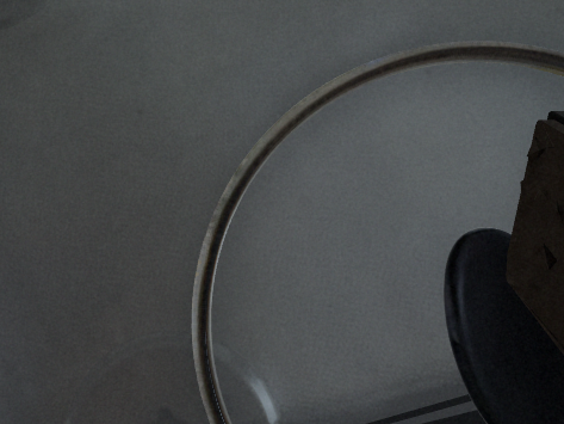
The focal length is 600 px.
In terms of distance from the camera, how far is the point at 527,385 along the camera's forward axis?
0.556 ft

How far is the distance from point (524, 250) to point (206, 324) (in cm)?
15.6

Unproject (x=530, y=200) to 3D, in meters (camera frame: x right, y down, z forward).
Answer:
(0.034, -0.002, 0.083)

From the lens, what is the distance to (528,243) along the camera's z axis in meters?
0.082

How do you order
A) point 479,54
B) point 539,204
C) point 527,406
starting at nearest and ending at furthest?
point 539,204, point 527,406, point 479,54

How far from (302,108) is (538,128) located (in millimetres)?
147

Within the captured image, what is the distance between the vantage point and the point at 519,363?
17.0 cm

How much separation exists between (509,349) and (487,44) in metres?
0.109

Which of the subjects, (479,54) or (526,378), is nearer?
(526,378)

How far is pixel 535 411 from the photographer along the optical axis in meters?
0.168

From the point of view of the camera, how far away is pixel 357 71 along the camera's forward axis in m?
0.222

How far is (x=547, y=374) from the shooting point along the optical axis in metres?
0.169

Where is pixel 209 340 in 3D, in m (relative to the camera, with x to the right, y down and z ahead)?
(-0.027, 0.048, 0.223)

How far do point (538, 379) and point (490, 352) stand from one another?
1.4 centimetres

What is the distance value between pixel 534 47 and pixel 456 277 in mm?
99

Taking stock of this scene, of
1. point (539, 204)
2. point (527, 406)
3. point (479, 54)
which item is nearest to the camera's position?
point (539, 204)

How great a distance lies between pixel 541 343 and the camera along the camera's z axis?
17.0 centimetres

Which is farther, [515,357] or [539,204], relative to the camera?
[515,357]

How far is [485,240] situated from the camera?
0.170 meters

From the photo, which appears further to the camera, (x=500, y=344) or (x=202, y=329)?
(x=202, y=329)

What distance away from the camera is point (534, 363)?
0.170m

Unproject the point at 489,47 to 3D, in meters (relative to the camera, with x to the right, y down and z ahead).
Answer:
(0.074, -0.059, 0.217)

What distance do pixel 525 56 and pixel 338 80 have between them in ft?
0.217
